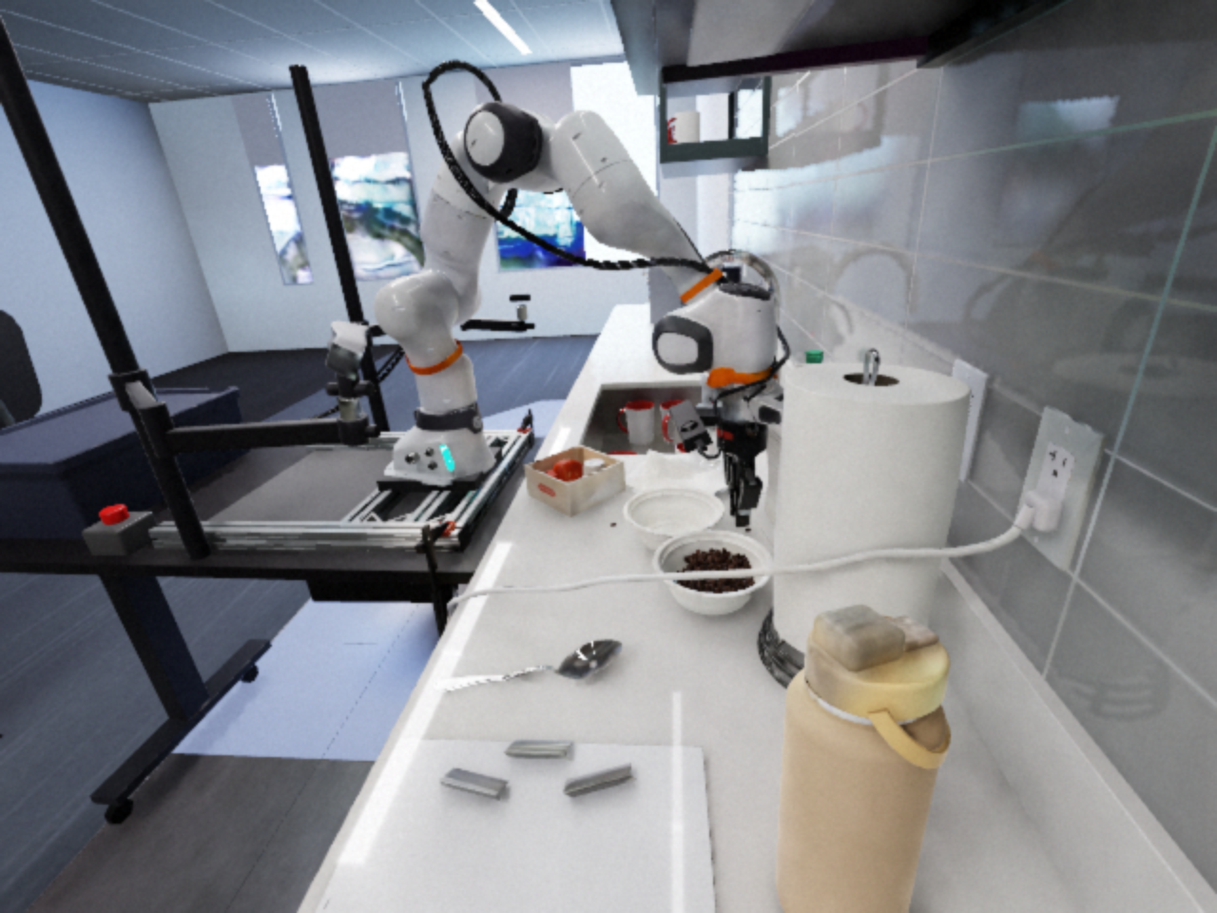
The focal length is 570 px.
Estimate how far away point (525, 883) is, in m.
0.448
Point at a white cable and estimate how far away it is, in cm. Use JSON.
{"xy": [1046, 512], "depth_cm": 44.2}
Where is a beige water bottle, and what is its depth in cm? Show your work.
Location: (845, 782)
Endpoints: (779, 790), (931, 799)
Size in the image = sqrt((931 - 779)^2 + (799 - 790)^2) = 152 px
Physical size: about 9.2 cm
Distance from the camera = focal length * physical size / size in the image = 570 * 9.2 / 152 = 34.5 cm
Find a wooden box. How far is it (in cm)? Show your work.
Location: (563, 503)
Endpoints: (532, 496), (623, 461)
Size in the image = sqrt((623 - 532)^2 + (496 - 461)^2) = 97 px
Physical size: about 17.9 cm
Distance from the camera = focal length * physical size / size in the image = 570 * 17.9 / 97 = 105.2 cm
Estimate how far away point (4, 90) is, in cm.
74.1
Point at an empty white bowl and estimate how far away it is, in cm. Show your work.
Location: (670, 516)
Endpoints: (665, 487), (682, 534)
Size in the image = sqrt((682 - 665)^2 + (534 - 487)^2) = 50 px
Physical size: about 8.5 cm
Distance from the camera = focal length * physical size / size in the image = 570 * 8.5 / 50 = 96.9 cm
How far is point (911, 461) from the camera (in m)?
0.481
